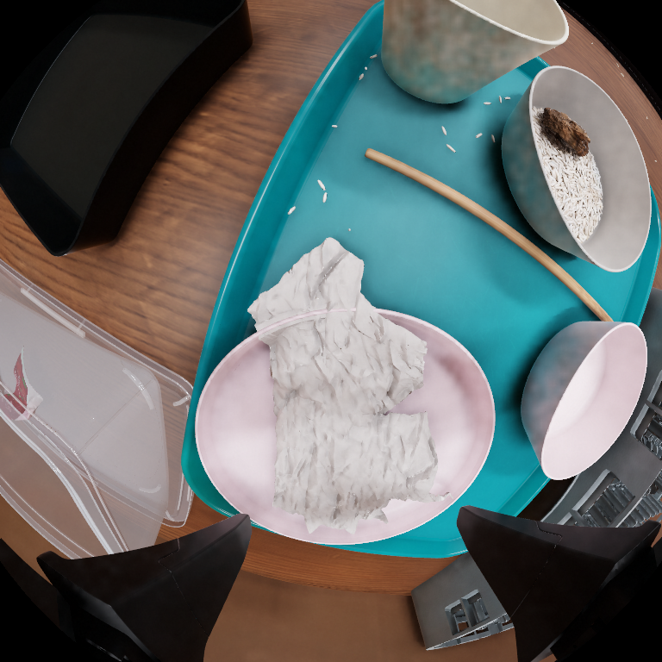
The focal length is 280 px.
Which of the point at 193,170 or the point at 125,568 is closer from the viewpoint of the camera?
the point at 125,568

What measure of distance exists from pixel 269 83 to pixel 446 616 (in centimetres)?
52.2

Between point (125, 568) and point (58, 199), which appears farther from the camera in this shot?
point (58, 199)

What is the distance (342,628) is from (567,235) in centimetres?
42.9

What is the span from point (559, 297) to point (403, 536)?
0.789 feet

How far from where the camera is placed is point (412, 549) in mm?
198

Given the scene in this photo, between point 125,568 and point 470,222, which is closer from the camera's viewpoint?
point 125,568

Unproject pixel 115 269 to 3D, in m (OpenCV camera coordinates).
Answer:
(-0.145, -0.041, 0.144)

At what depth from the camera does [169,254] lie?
14.3 centimetres

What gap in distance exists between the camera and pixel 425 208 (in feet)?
0.432

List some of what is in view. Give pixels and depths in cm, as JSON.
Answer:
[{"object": "pale pink bowl", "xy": [578, 379], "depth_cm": 15.9}, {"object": "brown food scrap", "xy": [558, 127], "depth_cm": 8.8}, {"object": "white rice", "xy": [577, 168], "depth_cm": 10.5}, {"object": "white grey bowl", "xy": [602, 249], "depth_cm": 11.1}, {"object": "crumpled white paper tissue", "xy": [327, 402], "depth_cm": 14.7}, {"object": "wooden chopstick", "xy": [504, 231], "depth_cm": 12.8}]

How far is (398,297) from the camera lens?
145mm

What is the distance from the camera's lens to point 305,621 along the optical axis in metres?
0.197

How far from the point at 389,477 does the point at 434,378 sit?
0.063 metres

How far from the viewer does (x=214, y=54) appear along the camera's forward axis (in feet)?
0.280

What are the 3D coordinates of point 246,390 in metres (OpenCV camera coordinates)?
(-0.050, 0.035, 0.156)

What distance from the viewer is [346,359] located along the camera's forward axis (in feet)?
0.440

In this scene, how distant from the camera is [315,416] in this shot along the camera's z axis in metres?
0.149
